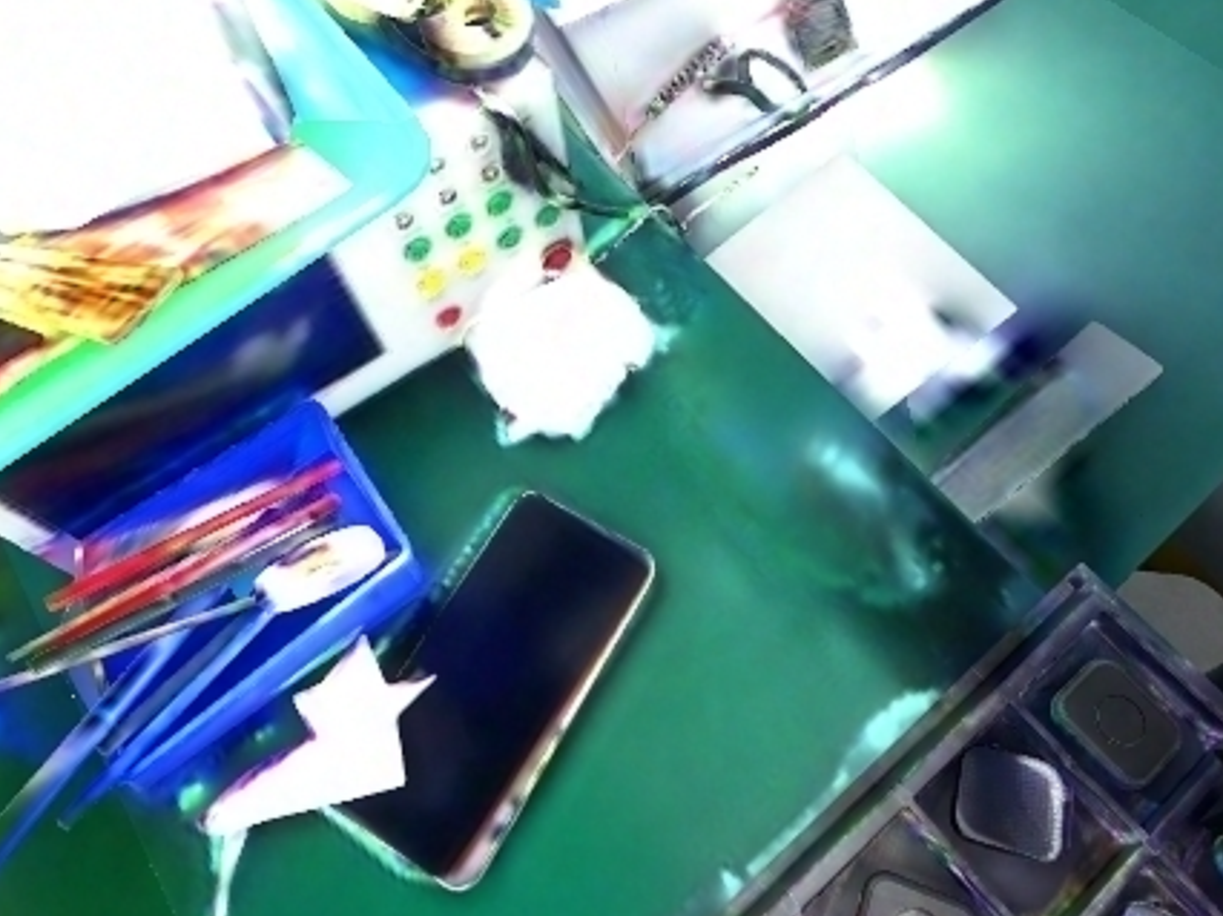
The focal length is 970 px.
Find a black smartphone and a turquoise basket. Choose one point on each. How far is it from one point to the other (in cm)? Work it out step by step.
Black smartphone: pixel (506, 661), depth ~ 44.4 cm
Turquoise basket: pixel (368, 124), depth ~ 38.0 cm
Difference across the image ~ 23.3 cm
Depth difference = 44.4 - 38.0 = 6.4 cm
Straight-line distance = sqrt(difference across the image**2 + depth difference**2) = sqrt(23.3**2 + 6.4**2) = 24.2 cm
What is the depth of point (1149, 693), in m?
0.438
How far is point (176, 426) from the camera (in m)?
0.439
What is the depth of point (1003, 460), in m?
0.541
